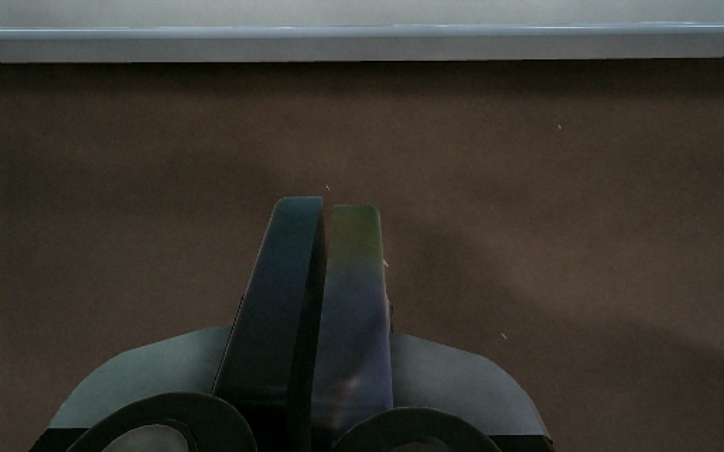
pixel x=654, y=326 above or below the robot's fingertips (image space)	below
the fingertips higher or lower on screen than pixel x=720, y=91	lower
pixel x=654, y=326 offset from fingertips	0.08 m right, 0.04 m down, 0.03 m forward
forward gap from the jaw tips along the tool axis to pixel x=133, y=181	0.05 m
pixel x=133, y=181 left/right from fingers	0.05 m left
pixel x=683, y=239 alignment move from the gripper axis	0.09 m right, 0.02 m down
